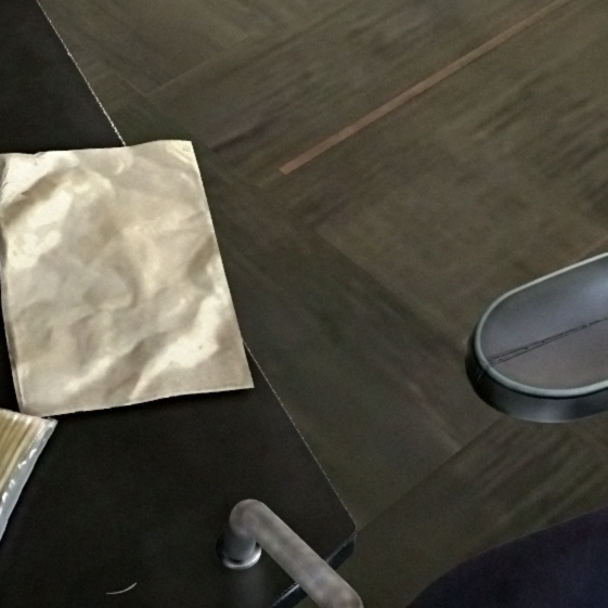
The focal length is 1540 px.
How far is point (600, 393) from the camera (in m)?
0.79
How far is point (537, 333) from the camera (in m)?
0.82
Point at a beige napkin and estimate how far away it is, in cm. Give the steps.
Location: (110, 217)
Endpoints: (1, 288), (220, 257)
Size in pixels = √((220 - 1)² + (288 - 257)²) = 221 px
Actual size ≈ 10.6 cm
Depth = focal length · actual size / size in pixels = 1540 · 10.6 / 221 = 73.9 cm
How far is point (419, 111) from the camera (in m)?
1.87
